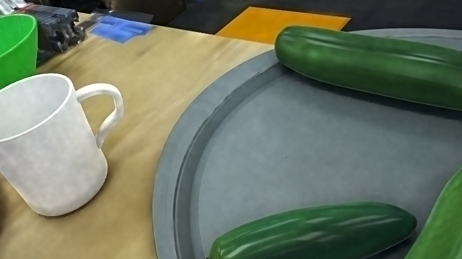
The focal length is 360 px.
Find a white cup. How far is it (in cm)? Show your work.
Location: (33, 139)
Edge pixels: (6, 178), (110, 84)
Size in pixels = √((110 − 6)² + (178 − 84)²) = 140 px
Actual size ≈ 9.1 cm
Depth = focal length × actual size ÷ size in pixels = 360 × 9.1 ÷ 140 = 23.4 cm
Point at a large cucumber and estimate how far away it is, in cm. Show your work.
Location: (397, 59)
Edge pixels: (378, 94), (388, 37)
Size in pixels = √((388 − 378)² + (94 − 37)²) = 58 px
Actual size ≈ 4.2 cm
Depth = focal length × actual size ÷ size in pixels = 360 × 4.2 ÷ 58 = 26.1 cm
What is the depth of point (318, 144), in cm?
26.2
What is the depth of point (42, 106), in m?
0.29
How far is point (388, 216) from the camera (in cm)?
18.5
